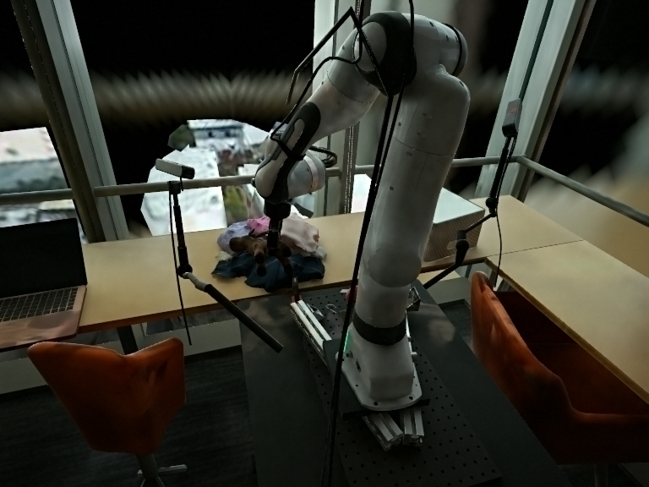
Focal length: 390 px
By my estimate, the brown plush toy at pixel (248, 241) is 116.3cm from the camera.
Of the point at (19, 330) and the point at (96, 168), the one farther from the camera is the point at (96, 168).
The distance from the point at (123, 403) to the brown plush toy at pixel (248, 241) is 53.5cm.
